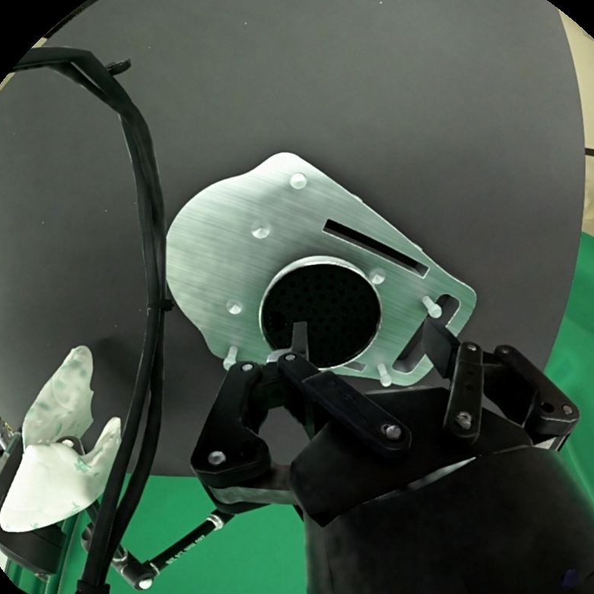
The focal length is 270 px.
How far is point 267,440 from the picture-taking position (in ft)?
1.16

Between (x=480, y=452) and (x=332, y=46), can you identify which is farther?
(x=332, y=46)

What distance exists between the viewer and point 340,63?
15.8 centimetres

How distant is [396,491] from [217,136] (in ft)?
0.77

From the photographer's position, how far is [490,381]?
10.6 centimetres

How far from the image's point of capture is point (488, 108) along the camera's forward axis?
16.1 cm

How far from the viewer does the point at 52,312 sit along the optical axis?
0.840 ft

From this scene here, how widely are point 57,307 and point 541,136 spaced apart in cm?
56.9

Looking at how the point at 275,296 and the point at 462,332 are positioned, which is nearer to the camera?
the point at 275,296

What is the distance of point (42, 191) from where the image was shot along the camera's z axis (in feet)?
0.62

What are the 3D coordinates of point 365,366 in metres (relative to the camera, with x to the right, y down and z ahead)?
(0.068, 0.068, 0.260)

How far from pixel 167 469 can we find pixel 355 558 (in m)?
0.54

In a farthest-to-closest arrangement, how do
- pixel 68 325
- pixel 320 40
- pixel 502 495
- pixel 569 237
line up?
1. pixel 68 325
2. pixel 569 237
3. pixel 320 40
4. pixel 502 495

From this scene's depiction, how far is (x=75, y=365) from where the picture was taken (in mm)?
202

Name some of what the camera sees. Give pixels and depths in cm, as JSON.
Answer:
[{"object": "white cloth", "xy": [58, 409], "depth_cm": 15.6}, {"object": "round perforated disc", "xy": [336, 325], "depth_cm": 19.8}, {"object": "drip tray", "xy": [295, 264], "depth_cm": 17.9}]

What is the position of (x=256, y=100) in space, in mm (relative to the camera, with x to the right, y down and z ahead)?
(-33, -151, 173)

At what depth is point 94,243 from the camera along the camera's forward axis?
221 millimetres

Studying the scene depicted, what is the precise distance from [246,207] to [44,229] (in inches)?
9.63
